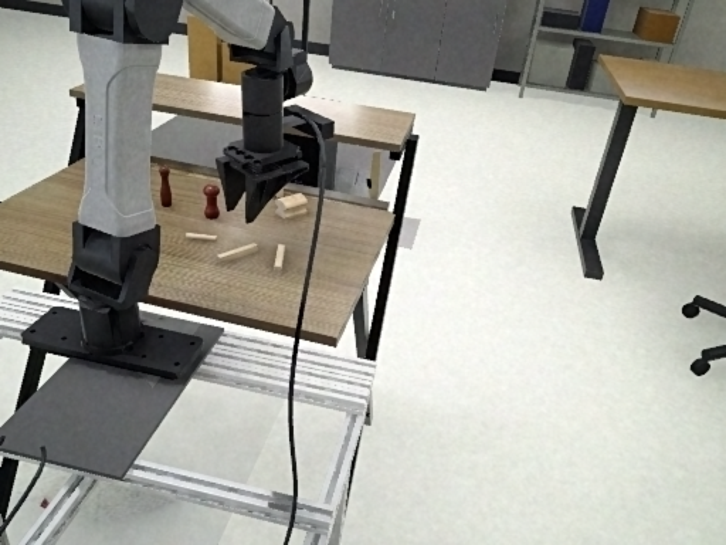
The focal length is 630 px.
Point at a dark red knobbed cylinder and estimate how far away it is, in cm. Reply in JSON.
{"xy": [211, 207], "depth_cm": 105.1}
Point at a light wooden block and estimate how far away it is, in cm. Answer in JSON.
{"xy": [294, 207], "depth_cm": 108.9}
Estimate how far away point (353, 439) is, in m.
0.695
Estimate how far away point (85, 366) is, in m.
0.714
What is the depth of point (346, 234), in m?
1.063
